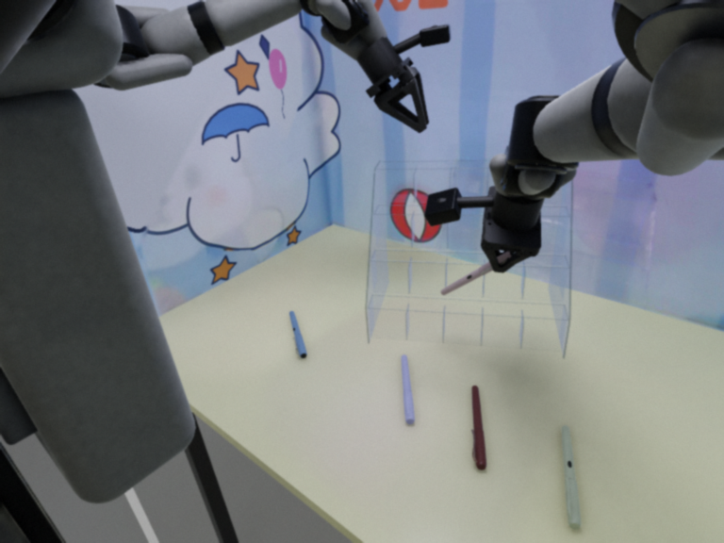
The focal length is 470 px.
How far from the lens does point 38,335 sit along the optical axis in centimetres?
27.0

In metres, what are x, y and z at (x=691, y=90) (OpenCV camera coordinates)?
(0.106, -0.058, 0.151)

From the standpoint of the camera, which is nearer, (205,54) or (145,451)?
(145,451)

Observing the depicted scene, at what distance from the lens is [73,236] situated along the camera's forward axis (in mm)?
269

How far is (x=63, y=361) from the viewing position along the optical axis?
284 millimetres

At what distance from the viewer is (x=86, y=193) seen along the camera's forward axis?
268mm

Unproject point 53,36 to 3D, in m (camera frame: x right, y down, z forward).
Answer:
(-0.148, -0.113, 0.225)

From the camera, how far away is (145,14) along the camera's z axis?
0.616 m

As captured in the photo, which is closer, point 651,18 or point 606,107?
point 651,18

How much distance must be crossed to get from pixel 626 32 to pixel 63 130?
0.887 ft

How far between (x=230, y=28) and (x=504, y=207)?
0.424m

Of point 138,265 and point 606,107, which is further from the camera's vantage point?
point 138,265

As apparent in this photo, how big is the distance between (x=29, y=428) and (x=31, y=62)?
224 millimetres

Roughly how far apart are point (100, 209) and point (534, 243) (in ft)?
1.490

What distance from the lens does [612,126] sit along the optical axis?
26.9 cm

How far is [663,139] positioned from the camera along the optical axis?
0.588 feet

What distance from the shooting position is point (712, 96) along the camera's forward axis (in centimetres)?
14.8
